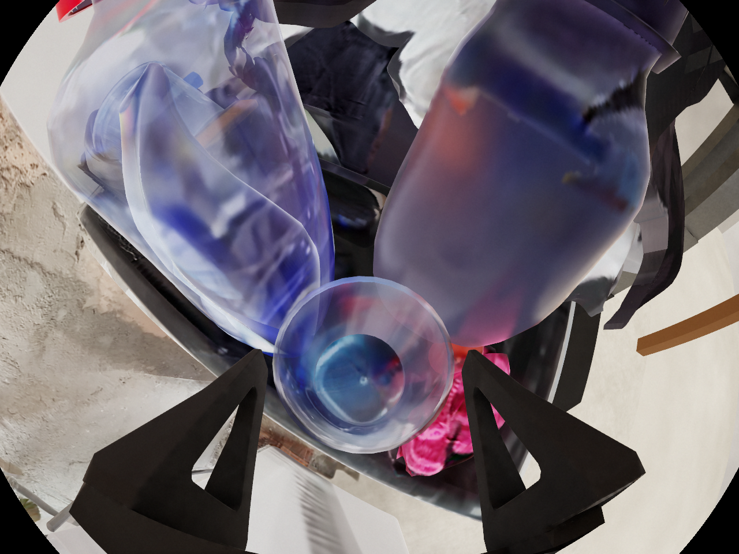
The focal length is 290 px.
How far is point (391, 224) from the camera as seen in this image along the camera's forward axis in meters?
0.113

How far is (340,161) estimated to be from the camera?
0.984 ft

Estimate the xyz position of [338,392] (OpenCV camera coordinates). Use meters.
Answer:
(-0.018, 0.067, 0.157)

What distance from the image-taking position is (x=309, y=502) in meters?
0.571

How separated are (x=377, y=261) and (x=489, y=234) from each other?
3.06 inches

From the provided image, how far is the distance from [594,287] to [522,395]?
5.25 inches

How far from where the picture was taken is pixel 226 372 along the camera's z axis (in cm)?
8.2

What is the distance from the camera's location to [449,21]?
0.360 feet

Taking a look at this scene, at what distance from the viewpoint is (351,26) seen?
0.138 meters

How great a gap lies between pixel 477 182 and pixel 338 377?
0.441 ft

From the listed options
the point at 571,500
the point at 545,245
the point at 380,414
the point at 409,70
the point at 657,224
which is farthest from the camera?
the point at 380,414

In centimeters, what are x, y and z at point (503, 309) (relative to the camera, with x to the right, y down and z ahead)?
(4.9, 1.2, 9.7)

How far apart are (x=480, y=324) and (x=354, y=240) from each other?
0.112 meters

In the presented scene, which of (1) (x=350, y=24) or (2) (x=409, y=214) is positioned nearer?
(2) (x=409, y=214)

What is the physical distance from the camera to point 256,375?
9.7 centimetres

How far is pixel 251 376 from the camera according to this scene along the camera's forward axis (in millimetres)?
92

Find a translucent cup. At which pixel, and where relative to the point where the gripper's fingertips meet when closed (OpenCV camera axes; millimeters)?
[354, 389], offset (-7, 32, 50)
